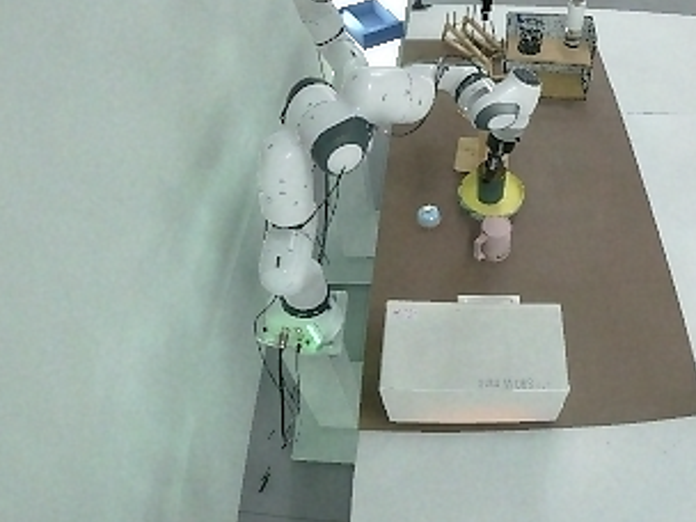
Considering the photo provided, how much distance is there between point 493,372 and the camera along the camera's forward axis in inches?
41.90

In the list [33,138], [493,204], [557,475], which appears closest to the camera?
[33,138]

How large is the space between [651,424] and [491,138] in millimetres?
766

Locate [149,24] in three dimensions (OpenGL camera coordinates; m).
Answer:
(-0.517, 0.554, -1.290)

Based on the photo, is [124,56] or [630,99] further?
[630,99]

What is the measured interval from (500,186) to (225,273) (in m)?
0.941

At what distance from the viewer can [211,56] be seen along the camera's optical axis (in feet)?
5.478

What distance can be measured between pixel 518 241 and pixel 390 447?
657mm

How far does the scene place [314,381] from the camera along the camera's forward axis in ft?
5.626

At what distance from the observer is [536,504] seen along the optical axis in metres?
1.074

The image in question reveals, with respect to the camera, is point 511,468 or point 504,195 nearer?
point 511,468

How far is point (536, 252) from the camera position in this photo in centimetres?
146.1

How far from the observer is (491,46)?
2071 mm

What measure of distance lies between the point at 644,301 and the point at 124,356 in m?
1.273

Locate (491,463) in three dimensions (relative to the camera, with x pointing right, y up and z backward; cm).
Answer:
(28.3, -43.9, -114.9)

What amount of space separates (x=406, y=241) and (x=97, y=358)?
0.850m

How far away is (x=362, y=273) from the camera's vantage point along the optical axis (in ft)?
7.941

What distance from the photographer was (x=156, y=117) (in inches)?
54.74

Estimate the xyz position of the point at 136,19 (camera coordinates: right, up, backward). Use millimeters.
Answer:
(-530, 538, -1226)

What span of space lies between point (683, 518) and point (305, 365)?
3.467 ft

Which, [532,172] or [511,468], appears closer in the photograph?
[511,468]

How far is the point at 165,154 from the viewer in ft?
4.780

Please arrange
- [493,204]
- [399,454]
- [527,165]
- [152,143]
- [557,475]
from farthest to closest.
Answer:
1. [527,165]
2. [493,204]
3. [152,143]
4. [399,454]
5. [557,475]
